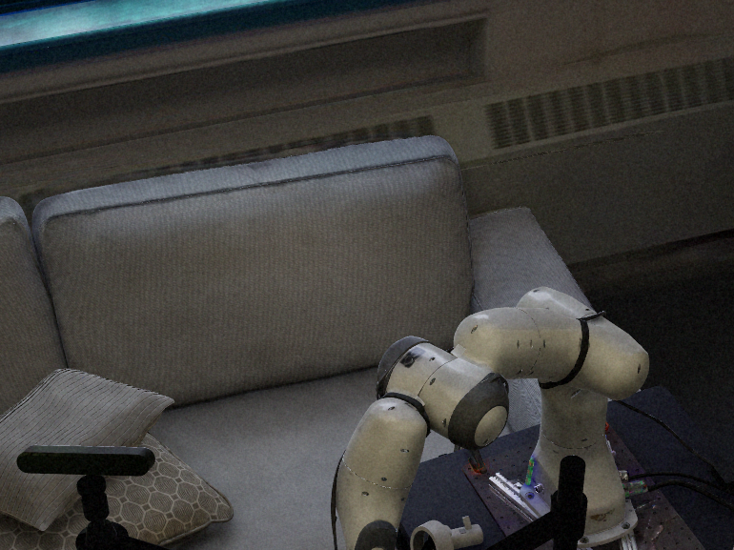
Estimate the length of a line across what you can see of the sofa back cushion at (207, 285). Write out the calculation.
Real size ≈ 91.6 cm
Opposite edges: (55, 311), (471, 240)
Apparent size = √((471 - 55)² + (311 - 240)²) = 422 px
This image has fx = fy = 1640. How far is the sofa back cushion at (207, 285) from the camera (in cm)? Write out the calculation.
Depth = focal length · real size / apparent size = 1640 · 91.6 / 422 = 356.0 cm
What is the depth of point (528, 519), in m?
2.88
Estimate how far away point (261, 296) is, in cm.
352.7
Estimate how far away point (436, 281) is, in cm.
364.5
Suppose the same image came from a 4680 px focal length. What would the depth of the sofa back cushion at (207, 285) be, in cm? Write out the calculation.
Depth = focal length · real size / apparent size = 4680 · 91.6 / 422 = 1015.8 cm
